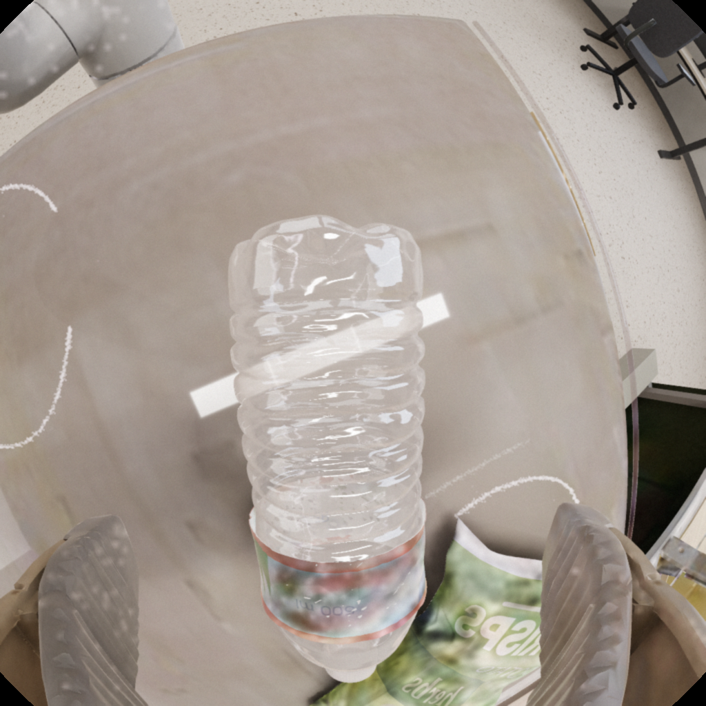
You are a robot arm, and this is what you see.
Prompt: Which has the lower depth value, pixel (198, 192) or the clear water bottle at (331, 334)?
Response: Looks like the clear water bottle at (331, 334).

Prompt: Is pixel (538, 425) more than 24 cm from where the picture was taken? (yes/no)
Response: no

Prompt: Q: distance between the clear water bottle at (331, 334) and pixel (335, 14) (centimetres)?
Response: Roughly 179.3 cm.

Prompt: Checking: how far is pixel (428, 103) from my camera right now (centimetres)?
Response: Roughly 14.6 cm.

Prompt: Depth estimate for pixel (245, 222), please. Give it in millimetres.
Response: Pixel (245, 222) sits about 130 mm away.

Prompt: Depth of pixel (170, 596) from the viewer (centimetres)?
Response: Pixel (170, 596) sits about 12.7 cm away.

